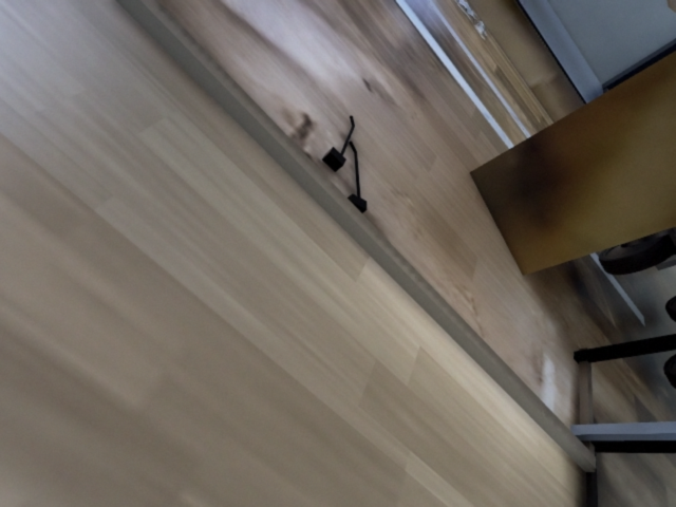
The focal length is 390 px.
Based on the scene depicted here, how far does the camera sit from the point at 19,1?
36.5 cm

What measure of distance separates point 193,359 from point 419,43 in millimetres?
868

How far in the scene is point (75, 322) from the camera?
30.3cm

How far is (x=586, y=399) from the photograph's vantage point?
75.1 centimetres

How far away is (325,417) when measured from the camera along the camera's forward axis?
0.409 meters

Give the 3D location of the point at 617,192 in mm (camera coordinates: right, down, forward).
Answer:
(475, -103, 666)

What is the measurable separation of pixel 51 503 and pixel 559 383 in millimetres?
784

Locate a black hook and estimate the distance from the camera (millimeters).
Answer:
(357,202), 533 millimeters

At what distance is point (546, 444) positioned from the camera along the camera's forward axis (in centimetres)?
64.5

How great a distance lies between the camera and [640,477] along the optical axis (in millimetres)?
817

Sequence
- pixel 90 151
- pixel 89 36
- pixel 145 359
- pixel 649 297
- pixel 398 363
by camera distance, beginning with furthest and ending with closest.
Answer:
pixel 649 297 > pixel 398 363 > pixel 89 36 > pixel 90 151 > pixel 145 359

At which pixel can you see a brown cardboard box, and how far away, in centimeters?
(575, 163), 69.5 centimeters

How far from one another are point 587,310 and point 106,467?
3.415ft

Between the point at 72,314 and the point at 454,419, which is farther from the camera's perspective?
the point at 454,419

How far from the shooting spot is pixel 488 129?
986mm

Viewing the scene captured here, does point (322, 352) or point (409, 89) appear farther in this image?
point (409, 89)

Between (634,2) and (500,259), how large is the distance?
4.840 ft

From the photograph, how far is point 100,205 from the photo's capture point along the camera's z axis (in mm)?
345

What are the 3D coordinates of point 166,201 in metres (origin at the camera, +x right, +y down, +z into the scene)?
(-0.168, -0.051, 0.385)
